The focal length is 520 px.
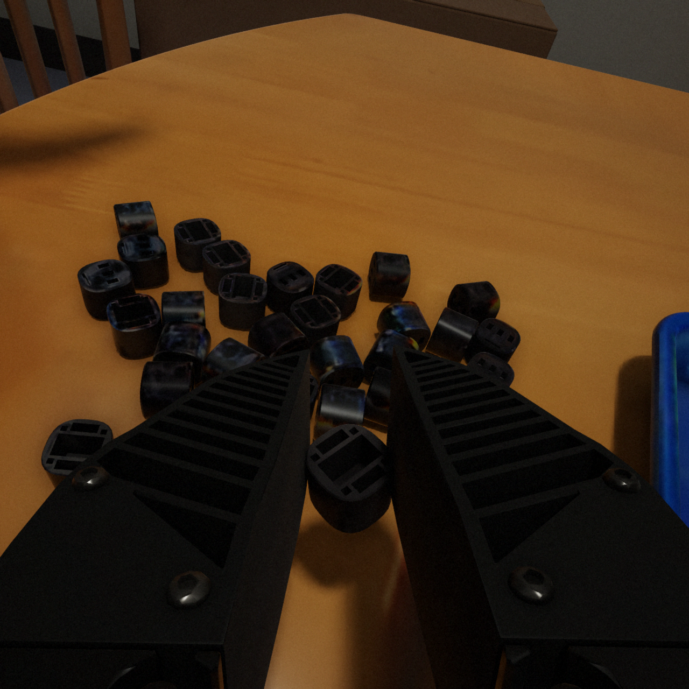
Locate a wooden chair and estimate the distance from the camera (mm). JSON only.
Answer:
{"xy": [34, 67], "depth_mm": 693}

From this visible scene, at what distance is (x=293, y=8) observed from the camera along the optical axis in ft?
3.928

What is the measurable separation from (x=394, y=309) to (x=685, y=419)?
109mm

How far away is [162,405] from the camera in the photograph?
0.140m

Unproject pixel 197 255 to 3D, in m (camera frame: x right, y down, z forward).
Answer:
(-0.053, -0.032, 0.187)

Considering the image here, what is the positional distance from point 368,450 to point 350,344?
0.063m

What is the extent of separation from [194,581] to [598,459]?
0.163 feet

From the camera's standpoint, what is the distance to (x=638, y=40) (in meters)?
1.564

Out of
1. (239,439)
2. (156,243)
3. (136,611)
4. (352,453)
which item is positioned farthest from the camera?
(156,243)

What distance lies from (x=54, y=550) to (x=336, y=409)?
0.321ft

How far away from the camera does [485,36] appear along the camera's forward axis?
1.210 meters

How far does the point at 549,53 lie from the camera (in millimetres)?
1620

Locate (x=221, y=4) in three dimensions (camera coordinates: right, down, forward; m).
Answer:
(-0.285, -0.788, 1.202)

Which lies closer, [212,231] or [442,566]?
[442,566]

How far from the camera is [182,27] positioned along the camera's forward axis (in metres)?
1.243

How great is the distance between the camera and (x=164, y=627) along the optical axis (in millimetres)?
42

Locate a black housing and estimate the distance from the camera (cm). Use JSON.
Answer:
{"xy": [345, 459], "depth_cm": 10.2}

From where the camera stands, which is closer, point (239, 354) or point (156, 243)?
point (239, 354)

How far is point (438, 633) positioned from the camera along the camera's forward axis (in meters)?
0.063
